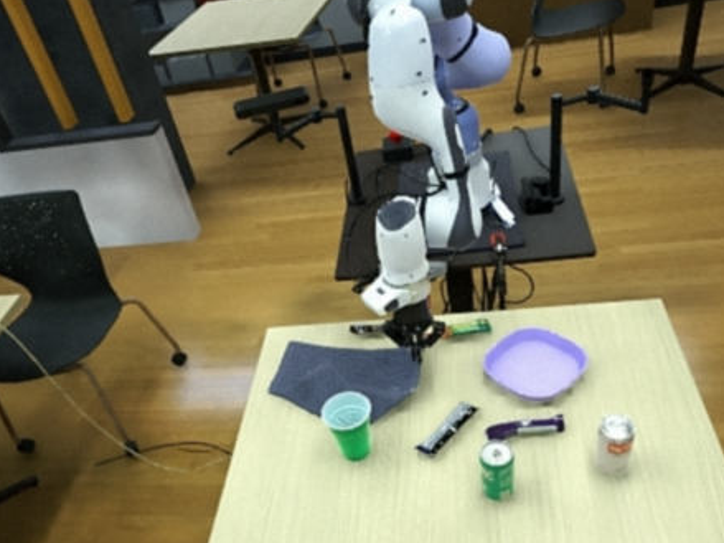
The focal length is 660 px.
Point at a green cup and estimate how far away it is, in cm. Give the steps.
Location: (355, 444)
Opposite edges: (346, 393), (346, 458)
Size in the image = 458 - 393 = 65 px
Real size ≈ 12.7 cm
Depth = focal length × real size / size in the image = 660 × 12.7 / 65 = 129.0 cm
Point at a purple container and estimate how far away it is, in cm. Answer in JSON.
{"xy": [561, 360], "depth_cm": 137.4}
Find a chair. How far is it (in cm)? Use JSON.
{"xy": [48, 322], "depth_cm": 245.0}
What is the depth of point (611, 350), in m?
1.37
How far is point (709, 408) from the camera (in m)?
2.08
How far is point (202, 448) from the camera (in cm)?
236.5
